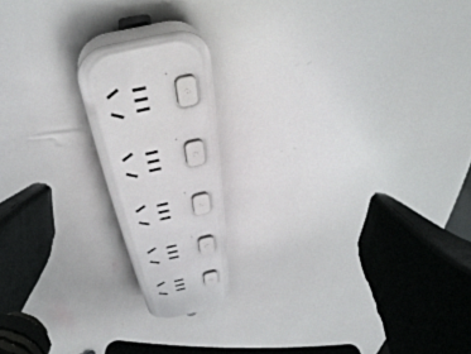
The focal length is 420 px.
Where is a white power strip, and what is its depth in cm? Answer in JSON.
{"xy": [178, 268], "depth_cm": 29.8}
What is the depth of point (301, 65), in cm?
26.3
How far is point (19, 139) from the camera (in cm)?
24.7
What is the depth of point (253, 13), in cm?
23.8
